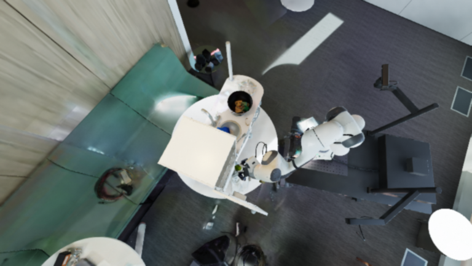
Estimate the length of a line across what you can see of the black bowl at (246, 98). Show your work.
Actual size ≈ 16.7 cm
Opposite edges: (231, 110), (248, 93)
Size in the image = sqrt((248 - 231)^2 + (110 - 93)^2) = 24 px
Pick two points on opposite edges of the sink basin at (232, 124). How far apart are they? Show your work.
Actual size ≈ 14.9 cm
Opposite edges: (224, 121), (240, 134)
Size in the image = sqrt((240 - 224)^2 + (134 - 121)^2) = 21 px
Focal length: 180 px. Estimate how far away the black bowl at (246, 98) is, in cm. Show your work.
Distance = focal length * actual size / size in the image = 180 * 16.7 / 24 = 125.2 cm
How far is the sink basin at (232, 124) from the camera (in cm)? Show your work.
Distance = focal length * actual size / size in the image = 180 * 14.9 / 21 = 127.7 cm
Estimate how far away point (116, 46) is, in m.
1.637
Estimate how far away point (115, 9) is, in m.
1.470
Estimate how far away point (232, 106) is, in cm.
129.6
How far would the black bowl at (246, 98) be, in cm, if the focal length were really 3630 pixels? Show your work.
Distance = focal length * actual size / size in the image = 3630 * 16.7 / 24 = 2525.9 cm
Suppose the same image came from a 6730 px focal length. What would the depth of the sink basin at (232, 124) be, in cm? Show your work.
Distance = focal length * actual size / size in the image = 6730 * 14.9 / 21 = 4775.1 cm
